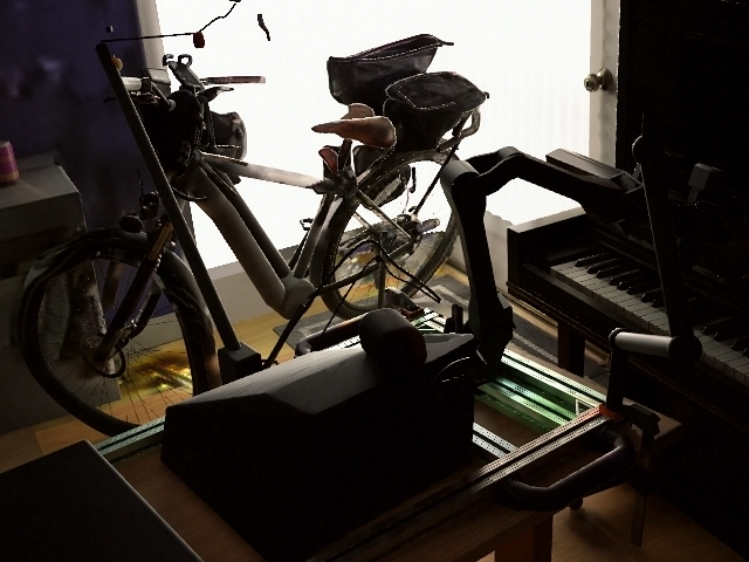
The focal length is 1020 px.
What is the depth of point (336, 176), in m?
3.08
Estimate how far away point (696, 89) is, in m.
2.09
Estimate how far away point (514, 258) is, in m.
2.23
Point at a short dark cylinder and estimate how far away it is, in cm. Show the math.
Location: (396, 333)
Opposite edges: (372, 360), (410, 322)
Apparent span = √((410 - 372)² + (360 - 322)²) = 54 px
Real span ≈ 7.4 cm
Depth = focal length × real span / apparent span = 1020 × 7.4 / 54 = 139.8 cm
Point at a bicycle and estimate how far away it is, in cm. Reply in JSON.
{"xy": [409, 122], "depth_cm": 313.0}
